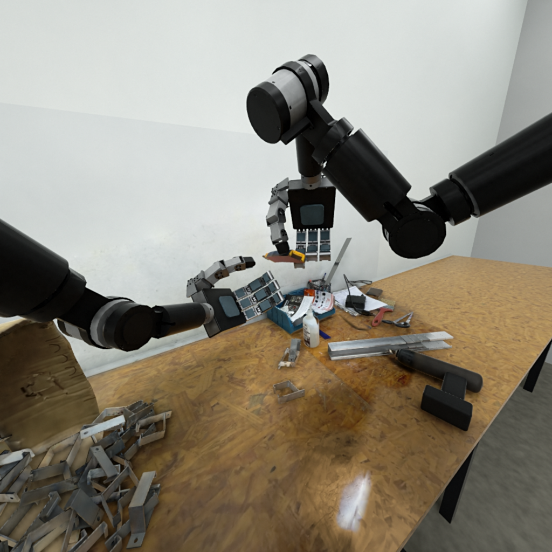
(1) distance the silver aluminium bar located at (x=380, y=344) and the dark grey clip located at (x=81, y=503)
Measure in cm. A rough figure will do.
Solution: 66 centimeters
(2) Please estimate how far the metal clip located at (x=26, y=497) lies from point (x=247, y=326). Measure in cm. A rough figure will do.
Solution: 57 centimeters
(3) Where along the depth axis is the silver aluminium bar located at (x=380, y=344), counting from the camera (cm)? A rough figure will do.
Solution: 60 centimeters
